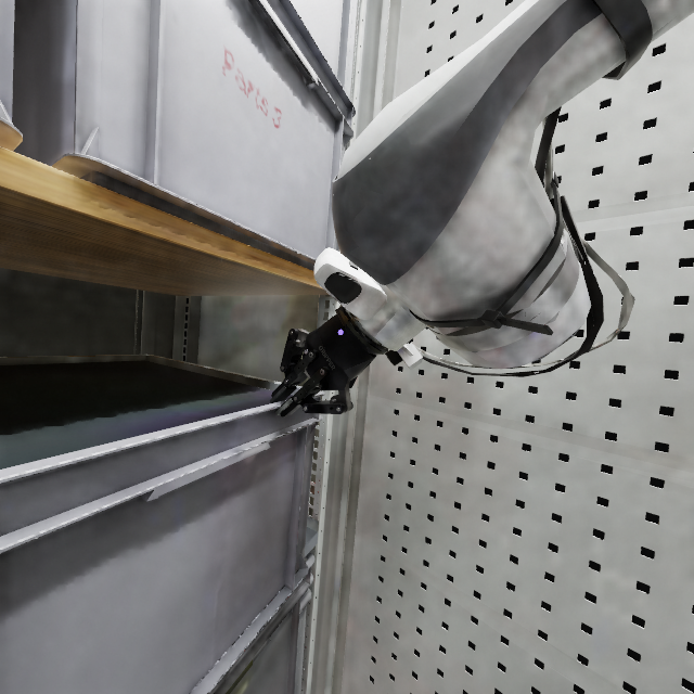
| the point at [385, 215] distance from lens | 4 inches |
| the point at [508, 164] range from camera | 4 inches |
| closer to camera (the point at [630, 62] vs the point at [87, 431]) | the point at [630, 62] |
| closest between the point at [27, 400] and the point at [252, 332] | the point at [27, 400] |
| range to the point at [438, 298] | 6 inches |
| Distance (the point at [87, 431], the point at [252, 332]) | 19 inches |
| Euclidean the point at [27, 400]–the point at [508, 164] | 20 inches |
